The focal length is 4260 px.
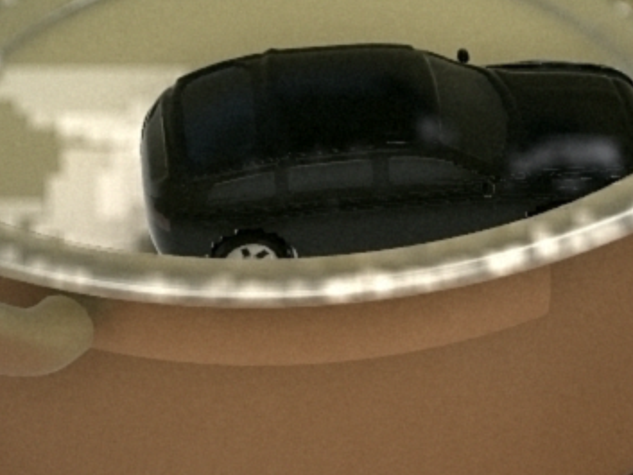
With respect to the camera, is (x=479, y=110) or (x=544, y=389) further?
(x=479, y=110)

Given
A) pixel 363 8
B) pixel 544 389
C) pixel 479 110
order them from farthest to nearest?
pixel 363 8
pixel 479 110
pixel 544 389

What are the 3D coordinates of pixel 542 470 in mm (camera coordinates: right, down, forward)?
(27, 28, 517)

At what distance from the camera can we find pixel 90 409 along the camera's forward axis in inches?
19.81

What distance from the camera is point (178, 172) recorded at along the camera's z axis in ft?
1.797

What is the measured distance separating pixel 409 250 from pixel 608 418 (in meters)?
0.057

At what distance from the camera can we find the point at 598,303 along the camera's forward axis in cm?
49.9

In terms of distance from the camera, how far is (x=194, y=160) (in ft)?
1.797

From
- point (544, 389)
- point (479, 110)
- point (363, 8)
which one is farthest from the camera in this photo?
point (363, 8)

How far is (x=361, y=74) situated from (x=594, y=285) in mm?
68

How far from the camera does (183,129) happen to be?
551 millimetres

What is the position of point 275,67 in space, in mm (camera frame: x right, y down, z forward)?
(-5, -22, 555)

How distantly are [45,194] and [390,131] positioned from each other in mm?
54

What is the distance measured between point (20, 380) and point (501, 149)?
81 millimetres

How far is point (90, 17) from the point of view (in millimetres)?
600

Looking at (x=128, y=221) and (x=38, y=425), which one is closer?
(x=38, y=425)

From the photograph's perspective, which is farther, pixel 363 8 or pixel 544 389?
pixel 363 8

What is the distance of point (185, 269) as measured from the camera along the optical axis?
46.8 centimetres

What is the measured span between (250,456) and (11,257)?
0.157ft

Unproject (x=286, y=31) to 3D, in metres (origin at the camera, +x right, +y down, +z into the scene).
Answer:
(-0.004, -0.029, 0.597)

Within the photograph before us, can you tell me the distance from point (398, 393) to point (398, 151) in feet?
0.187

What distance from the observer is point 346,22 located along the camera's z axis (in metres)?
0.598

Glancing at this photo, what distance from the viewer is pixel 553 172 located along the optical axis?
1.811ft
